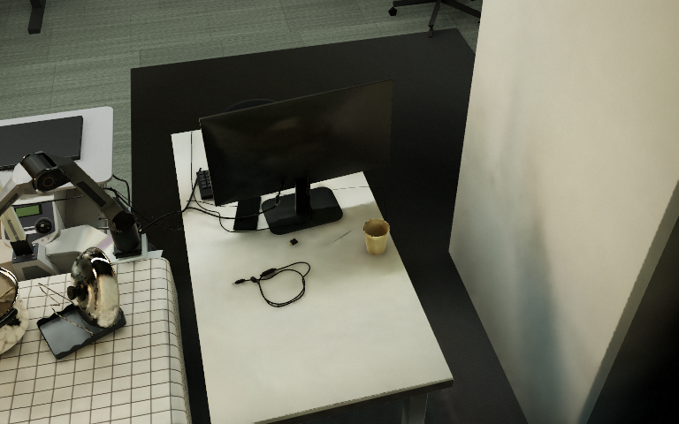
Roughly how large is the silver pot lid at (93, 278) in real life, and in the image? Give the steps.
Physical size ≈ 20.4 cm
Edges: (93, 246), (93, 325)
Size in pixels = 325 − 246 = 79 px
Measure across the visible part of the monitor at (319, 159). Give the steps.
Physical size ≈ 54.9 cm
Edges: (210, 182), (389, 145)
Size in pixels = √((389 − 210)² + (182 − 145)²) = 183 px
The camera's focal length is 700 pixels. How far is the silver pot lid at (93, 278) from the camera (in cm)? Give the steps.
Depth = focal length × physical size ÷ size in pixels = 700 × 20.4 ÷ 79 = 180.8 cm
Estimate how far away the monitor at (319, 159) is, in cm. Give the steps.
Depth = focal length × physical size ÷ size in pixels = 700 × 54.9 ÷ 183 = 210.0 cm
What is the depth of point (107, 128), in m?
2.393
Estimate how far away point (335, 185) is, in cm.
226.1
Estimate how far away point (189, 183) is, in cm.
227.7
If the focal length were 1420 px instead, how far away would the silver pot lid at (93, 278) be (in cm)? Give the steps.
Depth = focal length × physical size ÷ size in pixels = 1420 × 20.4 ÷ 79 = 366.7 cm
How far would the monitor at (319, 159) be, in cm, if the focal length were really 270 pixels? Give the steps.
Depth = focal length × physical size ÷ size in pixels = 270 × 54.9 ÷ 183 = 81.0 cm
